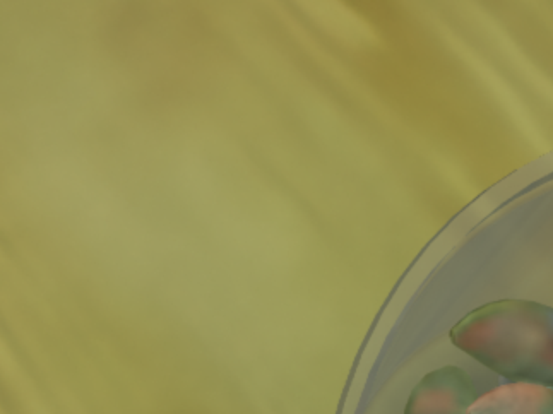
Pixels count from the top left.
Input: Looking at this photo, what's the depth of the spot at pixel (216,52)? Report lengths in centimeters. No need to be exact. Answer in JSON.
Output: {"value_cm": 29}
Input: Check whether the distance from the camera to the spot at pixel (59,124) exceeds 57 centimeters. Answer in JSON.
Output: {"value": false}
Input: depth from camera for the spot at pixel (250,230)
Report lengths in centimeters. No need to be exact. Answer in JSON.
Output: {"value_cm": 28}
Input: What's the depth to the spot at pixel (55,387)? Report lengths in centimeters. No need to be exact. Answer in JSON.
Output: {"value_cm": 26}
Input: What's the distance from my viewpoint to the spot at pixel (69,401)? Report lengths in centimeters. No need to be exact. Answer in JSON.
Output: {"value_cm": 26}
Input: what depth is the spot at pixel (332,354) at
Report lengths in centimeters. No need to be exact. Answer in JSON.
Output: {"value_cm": 27}
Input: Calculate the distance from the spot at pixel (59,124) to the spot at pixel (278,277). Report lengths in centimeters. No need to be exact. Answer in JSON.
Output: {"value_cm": 7}
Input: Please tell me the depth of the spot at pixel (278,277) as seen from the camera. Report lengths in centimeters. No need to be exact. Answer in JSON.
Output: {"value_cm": 28}
